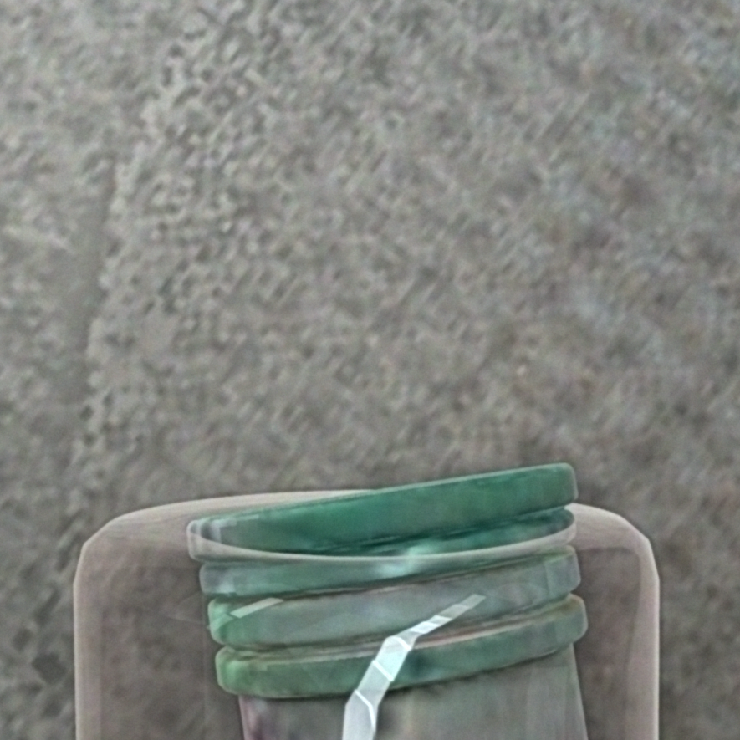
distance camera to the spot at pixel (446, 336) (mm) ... 154
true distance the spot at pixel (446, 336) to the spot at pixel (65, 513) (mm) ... 52
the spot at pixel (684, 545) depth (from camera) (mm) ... 155
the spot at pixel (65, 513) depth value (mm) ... 155
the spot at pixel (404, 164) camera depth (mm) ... 154
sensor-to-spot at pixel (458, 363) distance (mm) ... 155
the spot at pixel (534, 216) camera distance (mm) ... 154
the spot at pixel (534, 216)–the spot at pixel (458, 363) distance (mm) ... 20
